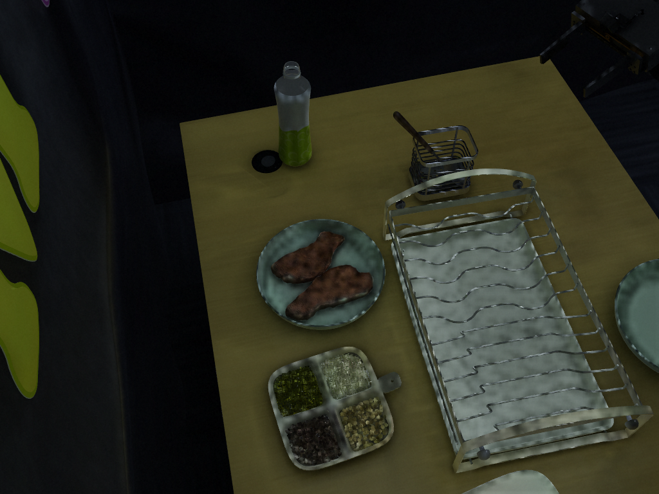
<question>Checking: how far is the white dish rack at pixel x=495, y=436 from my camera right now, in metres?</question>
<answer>around 0.809 m</answer>
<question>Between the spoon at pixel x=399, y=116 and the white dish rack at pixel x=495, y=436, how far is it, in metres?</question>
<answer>around 0.547 m</answer>
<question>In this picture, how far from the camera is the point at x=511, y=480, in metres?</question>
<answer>around 0.730 m</answer>
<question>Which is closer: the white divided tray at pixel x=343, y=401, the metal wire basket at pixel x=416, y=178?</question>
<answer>the white divided tray</answer>
